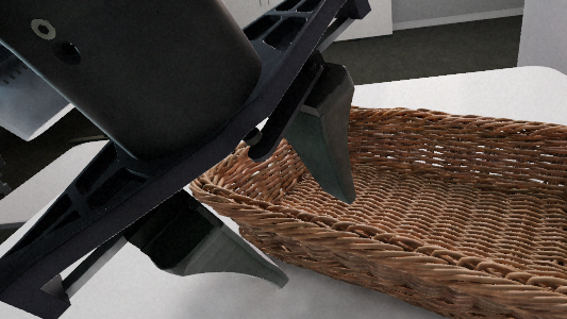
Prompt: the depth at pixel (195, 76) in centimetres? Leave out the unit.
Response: 11.3

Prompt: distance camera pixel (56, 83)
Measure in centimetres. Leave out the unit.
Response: 11.3

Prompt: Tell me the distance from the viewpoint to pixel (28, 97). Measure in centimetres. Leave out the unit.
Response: 17.6

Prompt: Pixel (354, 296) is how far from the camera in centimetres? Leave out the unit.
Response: 25.9

